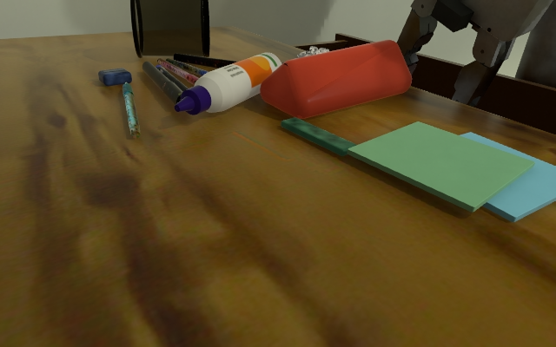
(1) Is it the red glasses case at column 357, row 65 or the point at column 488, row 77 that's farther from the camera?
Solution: The point at column 488, row 77
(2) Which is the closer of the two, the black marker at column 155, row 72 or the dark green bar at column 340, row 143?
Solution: The dark green bar
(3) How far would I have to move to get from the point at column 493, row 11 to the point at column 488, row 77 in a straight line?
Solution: 9.1cm
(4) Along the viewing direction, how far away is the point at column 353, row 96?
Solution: 37.6cm
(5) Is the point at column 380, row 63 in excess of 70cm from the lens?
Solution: Nope
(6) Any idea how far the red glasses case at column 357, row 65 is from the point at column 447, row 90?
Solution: 38.1cm
